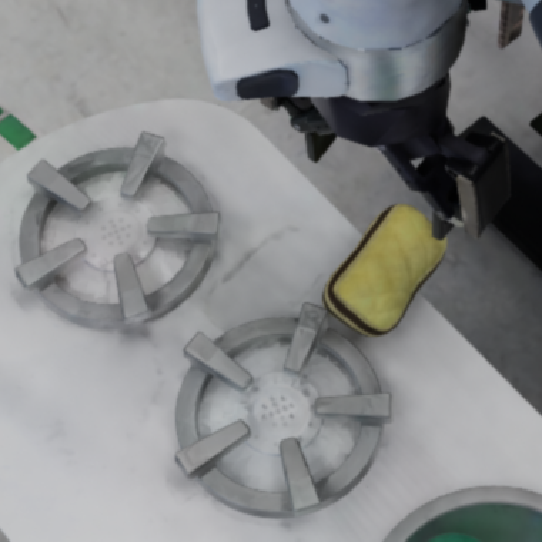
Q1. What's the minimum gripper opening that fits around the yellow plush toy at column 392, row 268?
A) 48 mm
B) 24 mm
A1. A

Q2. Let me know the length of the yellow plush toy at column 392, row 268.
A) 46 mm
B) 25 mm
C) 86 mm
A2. C

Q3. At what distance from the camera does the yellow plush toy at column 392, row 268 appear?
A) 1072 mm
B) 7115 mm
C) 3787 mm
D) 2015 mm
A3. A

